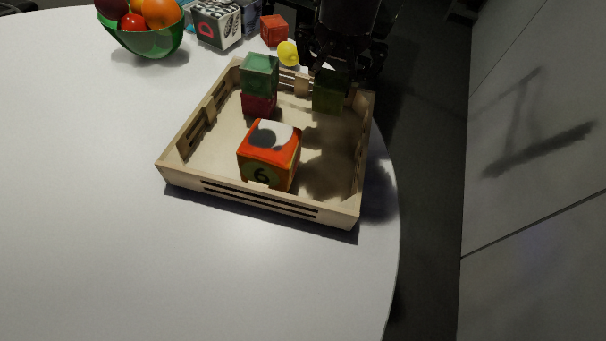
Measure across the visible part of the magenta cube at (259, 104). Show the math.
True size ~ 7.0 cm
Edges: (241, 106), (276, 103)
Size in pixels = sqrt((276 - 241)**2 + (106 - 103)**2) = 35 px
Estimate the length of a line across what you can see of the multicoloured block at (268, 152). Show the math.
True size ~ 9.2 cm
Edges: (239, 145), (299, 161)
Size in pixels = sqrt((299 - 239)**2 + (161 - 145)**2) = 62 px
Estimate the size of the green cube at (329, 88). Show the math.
True size ~ 7.6 cm
Edges: (324, 113), (333, 69)
Size in pixels = sqrt((333 - 324)**2 + (113 - 69)**2) = 45 px
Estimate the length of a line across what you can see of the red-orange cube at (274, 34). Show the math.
True size ~ 7.7 cm
Edges: (274, 15), (274, 47)
Size in pixels = 47 - 15 = 32 px
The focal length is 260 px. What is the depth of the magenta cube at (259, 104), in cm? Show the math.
Depth = focal length * true size / size in pixels = 260 * 7.0 / 35 = 52.0 cm
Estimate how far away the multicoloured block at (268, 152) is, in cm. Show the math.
Depth = focal length * true size / size in pixels = 260 * 9.2 / 62 = 38.6 cm
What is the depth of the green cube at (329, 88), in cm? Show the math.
Depth = focal length * true size / size in pixels = 260 * 7.6 / 45 = 43.9 cm
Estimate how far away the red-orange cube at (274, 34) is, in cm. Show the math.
Depth = focal length * true size / size in pixels = 260 * 7.7 / 32 = 62.6 cm
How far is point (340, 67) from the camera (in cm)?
190.3
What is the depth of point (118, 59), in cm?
55.2
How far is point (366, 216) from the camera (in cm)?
42.1
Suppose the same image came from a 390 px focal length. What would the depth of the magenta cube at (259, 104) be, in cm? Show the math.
Depth = focal length * true size / size in pixels = 390 * 7.0 / 35 = 78.0 cm
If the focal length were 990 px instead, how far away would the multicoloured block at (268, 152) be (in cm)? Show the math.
Depth = focal length * true size / size in pixels = 990 * 9.2 / 62 = 146.9 cm
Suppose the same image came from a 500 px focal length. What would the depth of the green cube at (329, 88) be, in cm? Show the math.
Depth = focal length * true size / size in pixels = 500 * 7.6 / 45 = 84.4 cm
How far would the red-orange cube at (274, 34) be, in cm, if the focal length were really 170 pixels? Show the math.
Depth = focal length * true size / size in pixels = 170 * 7.7 / 32 = 40.9 cm
